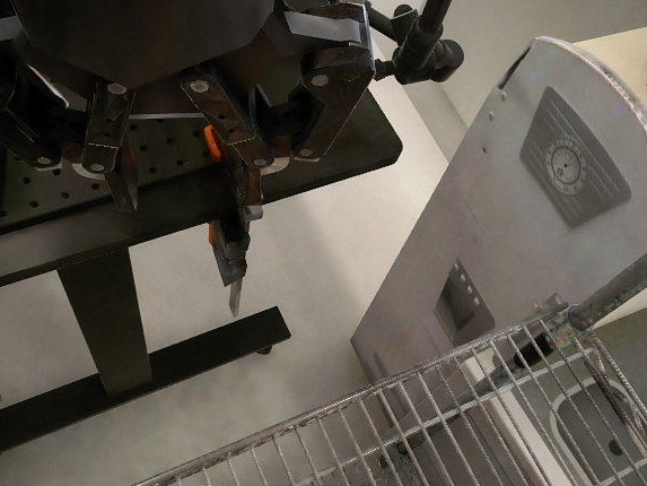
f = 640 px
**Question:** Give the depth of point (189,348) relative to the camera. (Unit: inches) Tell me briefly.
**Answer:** About 47.2 inches from the camera.

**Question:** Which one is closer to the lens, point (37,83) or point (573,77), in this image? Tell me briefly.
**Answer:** Looks like point (37,83).

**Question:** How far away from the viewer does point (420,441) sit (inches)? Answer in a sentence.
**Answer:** That's 40.7 inches.

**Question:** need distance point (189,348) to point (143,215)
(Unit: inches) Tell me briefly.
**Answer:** Somewhere around 27.1 inches.

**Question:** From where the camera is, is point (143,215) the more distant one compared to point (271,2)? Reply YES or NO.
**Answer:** YES.

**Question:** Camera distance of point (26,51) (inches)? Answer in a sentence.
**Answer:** I'd say 7.5 inches.

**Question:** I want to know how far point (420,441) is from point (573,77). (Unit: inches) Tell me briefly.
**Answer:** Straight line: 25.4 inches.

